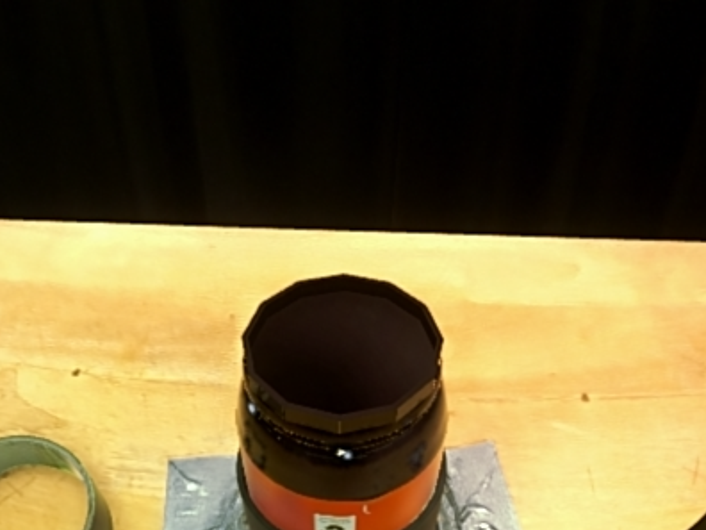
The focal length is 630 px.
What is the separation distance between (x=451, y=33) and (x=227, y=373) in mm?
458

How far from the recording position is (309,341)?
194 mm

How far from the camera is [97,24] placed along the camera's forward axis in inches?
24.17

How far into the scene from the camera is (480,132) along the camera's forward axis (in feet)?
2.314

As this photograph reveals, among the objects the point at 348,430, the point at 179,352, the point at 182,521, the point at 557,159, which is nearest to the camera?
the point at 348,430

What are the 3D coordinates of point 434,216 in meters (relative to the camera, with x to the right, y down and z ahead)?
(0.103, -0.060, 0.795)

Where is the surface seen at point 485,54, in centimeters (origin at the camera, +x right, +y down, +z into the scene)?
(14.4, -22.4, 64.4)

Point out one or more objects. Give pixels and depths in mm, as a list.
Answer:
- wide open ring (36,450): 281 mm
- jar (327,380): 182 mm

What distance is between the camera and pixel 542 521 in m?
0.277

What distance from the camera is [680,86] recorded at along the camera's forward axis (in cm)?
63.8

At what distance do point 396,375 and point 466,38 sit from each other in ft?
1.775

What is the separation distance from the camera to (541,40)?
0.622 meters

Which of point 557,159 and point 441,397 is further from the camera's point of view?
point 557,159

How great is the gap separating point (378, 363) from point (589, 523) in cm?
16.8

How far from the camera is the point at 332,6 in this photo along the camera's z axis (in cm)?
56.9

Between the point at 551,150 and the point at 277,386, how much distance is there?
1.976 ft

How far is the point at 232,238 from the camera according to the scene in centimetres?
44.8

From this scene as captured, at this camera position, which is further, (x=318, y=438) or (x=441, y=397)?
(x=441, y=397)
